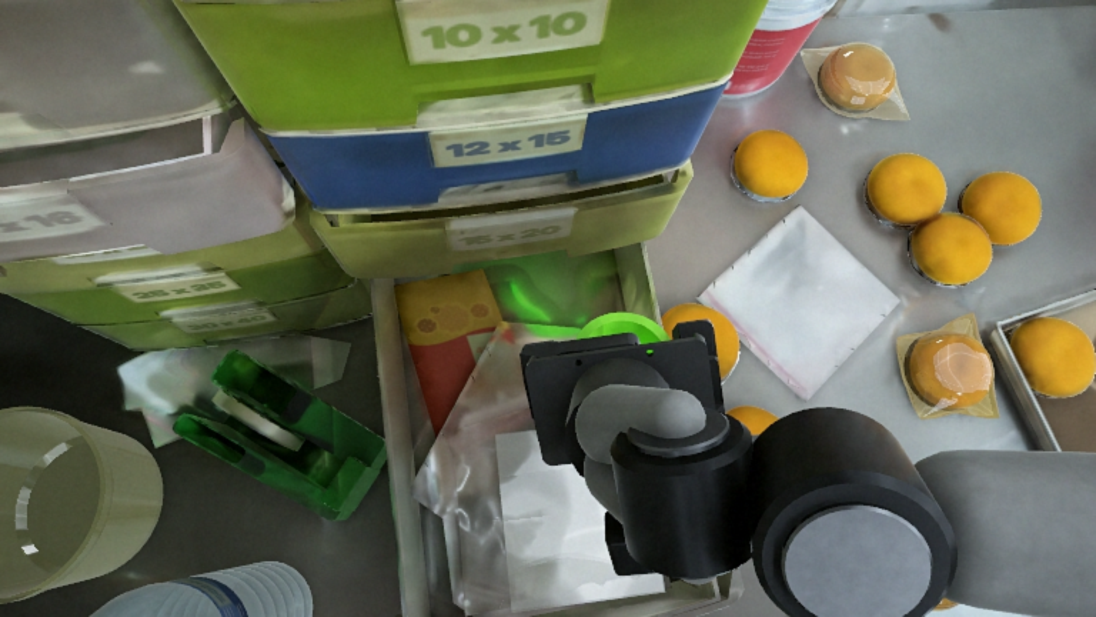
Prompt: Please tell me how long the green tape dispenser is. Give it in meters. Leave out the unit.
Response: 0.161

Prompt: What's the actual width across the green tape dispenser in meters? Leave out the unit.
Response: 0.087

